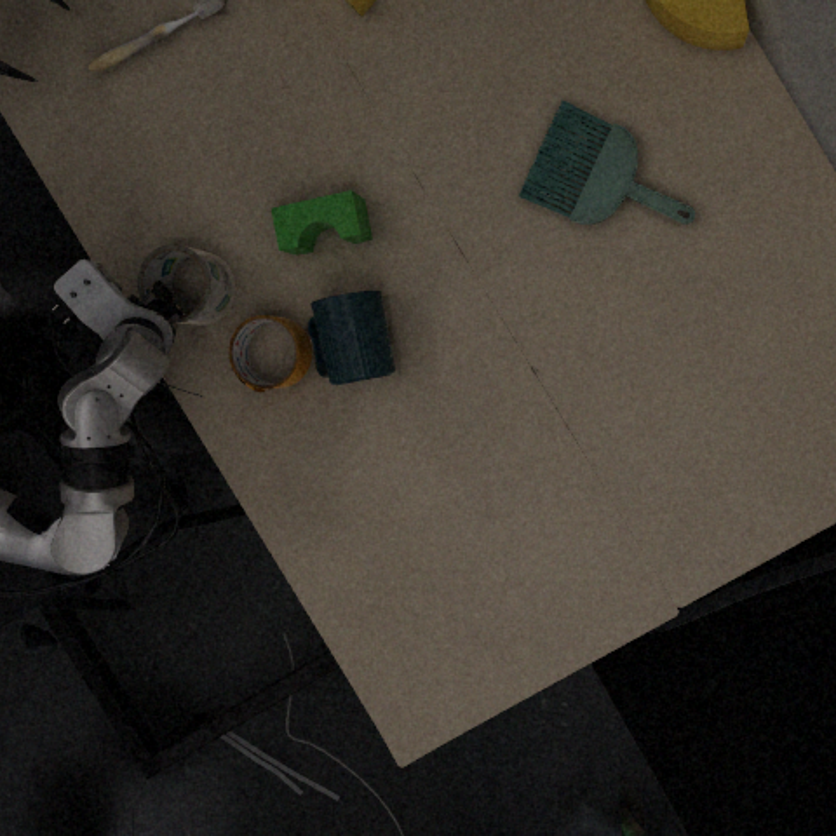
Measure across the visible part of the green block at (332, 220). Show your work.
Physical size ≈ 10.7 cm
Edges: (275, 232), (367, 214)
Apparent size = √((367 - 275)² + (232 - 214)²) = 94 px
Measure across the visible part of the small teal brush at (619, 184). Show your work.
Physical size ≈ 19.4 cm
Edges: (540, 148), (694, 218)
Apparent size = √((694 - 540)² + (218 - 148)²) = 169 px
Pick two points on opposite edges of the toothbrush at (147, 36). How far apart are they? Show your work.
Physical size ≈ 14.7 cm
Edges: (90, 69), (191, 12)
Apparent size = √((191 - 90)² + (69 - 12)²) = 116 px
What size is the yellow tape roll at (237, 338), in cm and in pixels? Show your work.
Physical size ≈ 9.5 cm
Edges: (228, 353), (311, 353)
Apparent size = 311 - 228 = 83 px
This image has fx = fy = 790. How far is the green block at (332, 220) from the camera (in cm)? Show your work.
Distance from the camera = focal length × physical size / apparent size = 790 × 10.7 / 94 = 89.9 cm
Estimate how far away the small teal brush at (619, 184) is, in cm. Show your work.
Distance from the camera = focal length × physical size / apparent size = 790 × 19.4 / 169 = 90.7 cm
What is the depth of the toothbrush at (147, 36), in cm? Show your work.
Distance from the camera = focal length × physical size / apparent size = 790 × 14.7 / 116 = 100.1 cm
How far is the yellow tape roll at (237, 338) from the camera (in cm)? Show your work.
Distance from the camera = focal length × physical size / apparent size = 790 × 9.5 / 83 = 90.4 cm
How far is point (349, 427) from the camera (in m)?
0.971
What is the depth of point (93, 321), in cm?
82.3
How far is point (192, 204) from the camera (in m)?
0.973
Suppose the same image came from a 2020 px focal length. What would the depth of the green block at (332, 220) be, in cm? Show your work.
Distance from the camera = focal length × physical size / apparent size = 2020 × 10.7 / 94 = 229.9 cm
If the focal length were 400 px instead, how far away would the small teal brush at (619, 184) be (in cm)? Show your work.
Distance from the camera = focal length × physical size / apparent size = 400 × 19.4 / 169 = 45.9 cm
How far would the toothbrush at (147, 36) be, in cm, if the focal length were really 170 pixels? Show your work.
Distance from the camera = focal length × physical size / apparent size = 170 × 14.7 / 116 = 21.5 cm
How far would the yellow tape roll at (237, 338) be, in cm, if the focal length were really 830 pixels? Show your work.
Distance from the camera = focal length × physical size / apparent size = 830 × 9.5 / 83 = 95.0 cm
